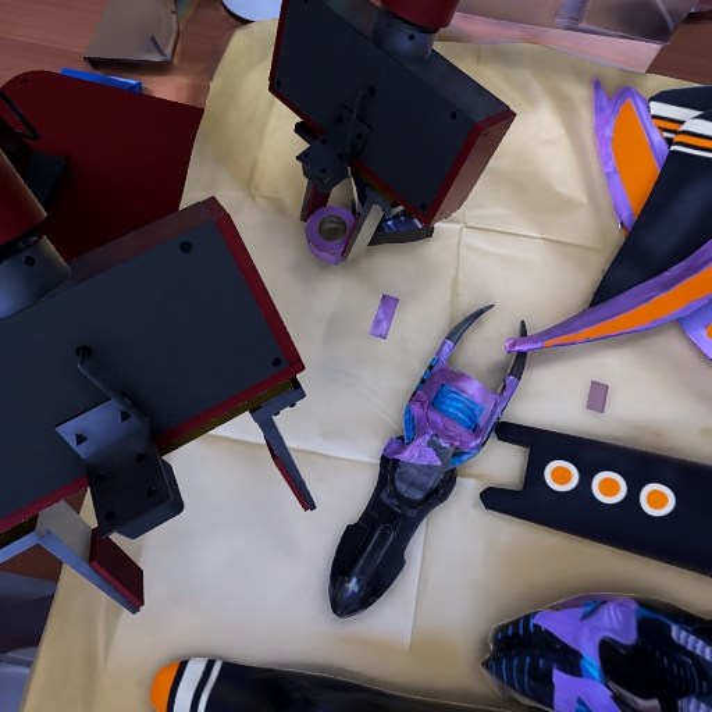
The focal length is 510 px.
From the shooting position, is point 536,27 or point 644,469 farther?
point 536,27

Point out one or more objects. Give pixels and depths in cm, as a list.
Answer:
- purple tape roll (328, 221): 43.0 cm

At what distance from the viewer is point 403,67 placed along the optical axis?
28.9cm

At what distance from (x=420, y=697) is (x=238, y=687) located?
12.1 centimetres

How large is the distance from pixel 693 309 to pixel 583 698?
298 mm

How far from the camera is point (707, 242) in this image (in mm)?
424

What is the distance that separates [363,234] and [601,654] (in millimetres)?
329

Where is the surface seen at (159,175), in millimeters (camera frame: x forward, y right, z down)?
(914, -356, -325)

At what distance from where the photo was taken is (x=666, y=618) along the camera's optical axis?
1.109 feet

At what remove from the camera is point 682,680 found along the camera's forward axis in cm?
33.9

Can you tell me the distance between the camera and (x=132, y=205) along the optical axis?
896 millimetres

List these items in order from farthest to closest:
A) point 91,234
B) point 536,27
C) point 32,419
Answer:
point 91,234 > point 536,27 > point 32,419

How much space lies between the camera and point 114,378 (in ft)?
0.624

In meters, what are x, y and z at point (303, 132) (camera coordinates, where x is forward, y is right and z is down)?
(0.367, -0.038, -0.162)

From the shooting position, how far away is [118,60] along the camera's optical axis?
4.472ft

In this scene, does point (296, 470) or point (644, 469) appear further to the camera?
point (644, 469)

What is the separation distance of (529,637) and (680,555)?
133 mm

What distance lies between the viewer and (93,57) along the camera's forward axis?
1333 mm
